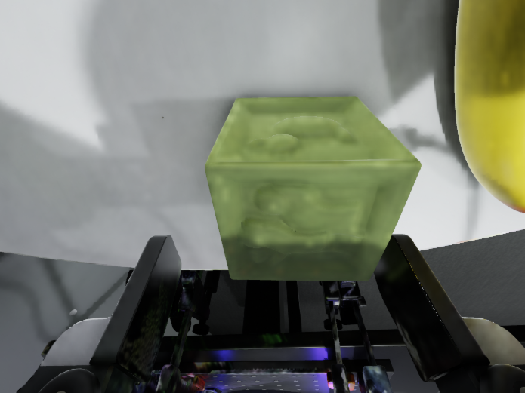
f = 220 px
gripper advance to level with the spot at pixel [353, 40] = 3.6 cm.
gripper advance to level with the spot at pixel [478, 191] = 3.4 cm.
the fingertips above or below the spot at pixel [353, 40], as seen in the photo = Below.
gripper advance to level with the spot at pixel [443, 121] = 3.5 cm.
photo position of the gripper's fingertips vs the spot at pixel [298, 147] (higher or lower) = Lower.
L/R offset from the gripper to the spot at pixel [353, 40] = Right: 2.8 cm.
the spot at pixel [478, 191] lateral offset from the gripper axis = Right: 11.5 cm.
